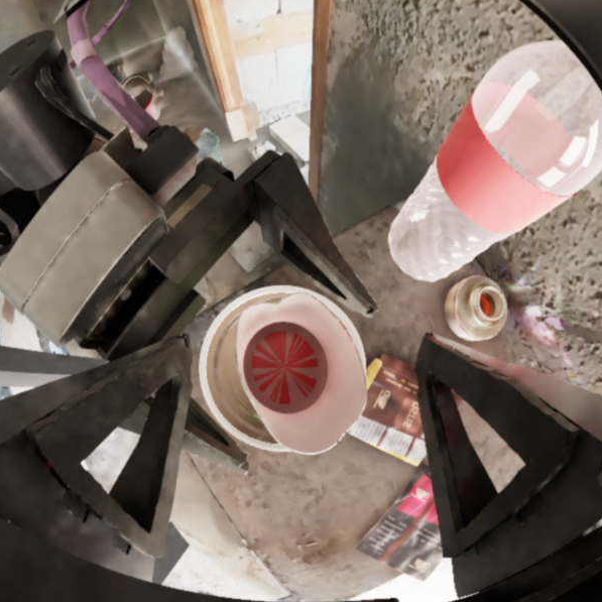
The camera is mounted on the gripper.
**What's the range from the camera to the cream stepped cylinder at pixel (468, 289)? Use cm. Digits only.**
22.9

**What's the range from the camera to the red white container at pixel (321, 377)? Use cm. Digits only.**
17.3

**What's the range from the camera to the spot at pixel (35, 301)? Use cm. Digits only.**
5.1

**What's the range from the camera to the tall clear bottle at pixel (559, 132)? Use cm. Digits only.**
6.9

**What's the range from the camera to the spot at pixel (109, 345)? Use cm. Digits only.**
13.4

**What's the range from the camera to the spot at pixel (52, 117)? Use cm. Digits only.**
8.6

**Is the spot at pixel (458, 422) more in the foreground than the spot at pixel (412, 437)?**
Yes.

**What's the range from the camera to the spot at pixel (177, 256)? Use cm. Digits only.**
11.5

